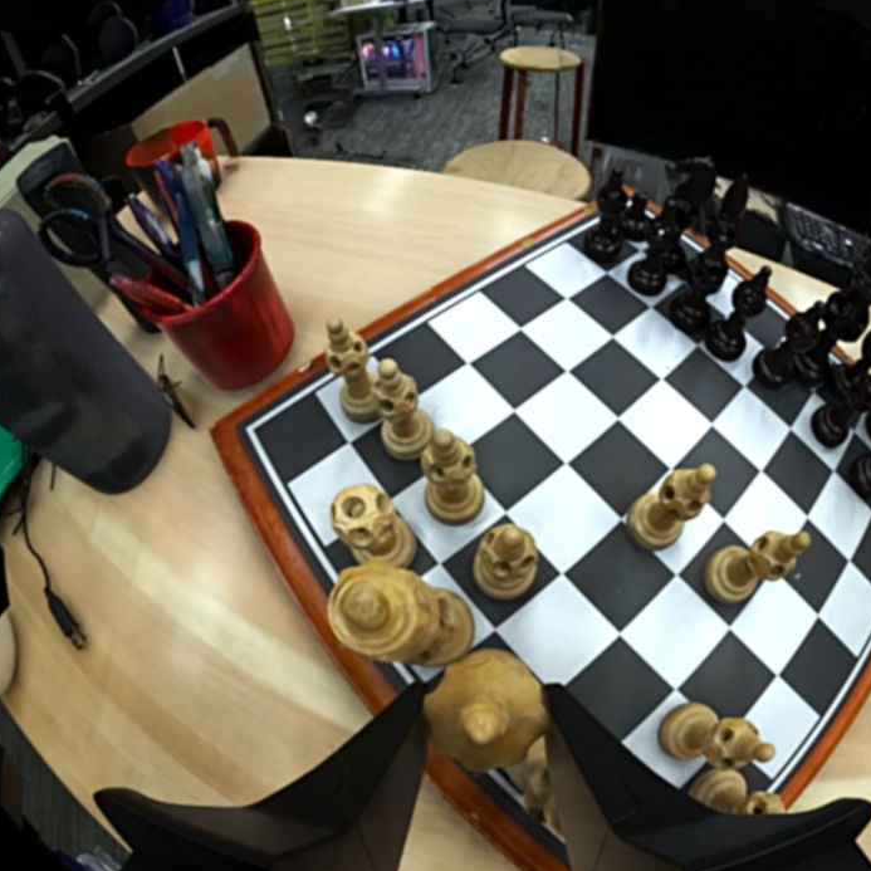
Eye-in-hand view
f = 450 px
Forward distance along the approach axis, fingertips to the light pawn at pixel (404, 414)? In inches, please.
Around 3.9in.

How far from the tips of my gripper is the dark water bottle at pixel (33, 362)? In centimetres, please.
Around 23.3cm.

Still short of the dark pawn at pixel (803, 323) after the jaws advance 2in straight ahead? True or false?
True.

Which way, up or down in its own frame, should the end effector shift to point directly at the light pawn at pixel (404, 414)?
Up.

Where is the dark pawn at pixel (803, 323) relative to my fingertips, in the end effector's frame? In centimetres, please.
17.2cm right, 10.6cm up, 11.8cm forward.

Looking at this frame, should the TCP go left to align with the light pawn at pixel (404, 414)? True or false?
True.

